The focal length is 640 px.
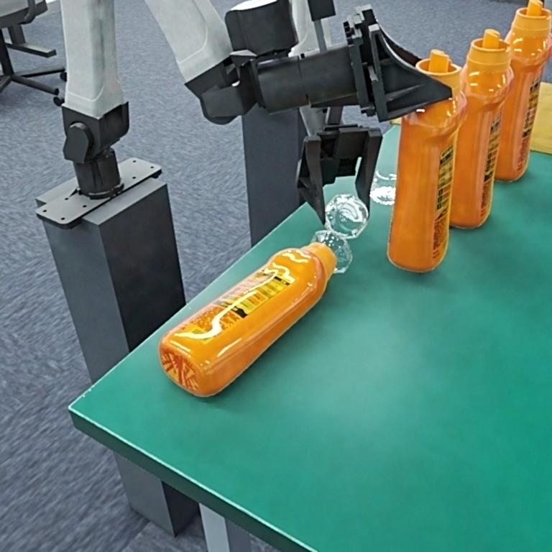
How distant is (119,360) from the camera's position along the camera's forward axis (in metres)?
1.089

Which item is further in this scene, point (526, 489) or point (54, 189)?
point (54, 189)

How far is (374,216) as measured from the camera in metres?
1.014

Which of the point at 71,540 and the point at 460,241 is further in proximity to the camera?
the point at 71,540

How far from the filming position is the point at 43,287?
2124 mm

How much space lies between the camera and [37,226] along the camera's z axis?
242.4 centimetres

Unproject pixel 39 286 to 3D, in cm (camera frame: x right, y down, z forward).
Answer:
(-78.3, 3.5, 212.8)

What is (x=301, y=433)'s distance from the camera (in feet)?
2.235

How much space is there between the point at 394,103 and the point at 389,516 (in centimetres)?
43.1

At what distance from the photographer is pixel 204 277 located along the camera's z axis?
213.0cm

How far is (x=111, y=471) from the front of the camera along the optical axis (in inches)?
60.40

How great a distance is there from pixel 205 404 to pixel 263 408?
0.216ft

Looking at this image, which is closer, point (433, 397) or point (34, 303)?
point (433, 397)

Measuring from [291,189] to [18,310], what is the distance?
1132 mm

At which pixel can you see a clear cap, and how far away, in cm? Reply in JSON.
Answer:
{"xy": [345, 215], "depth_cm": 92.6}

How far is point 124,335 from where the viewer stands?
3.376 feet

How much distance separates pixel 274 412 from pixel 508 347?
0.295 metres

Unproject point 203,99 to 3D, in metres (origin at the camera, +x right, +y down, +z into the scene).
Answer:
(-0.085, -0.207, 0.754)
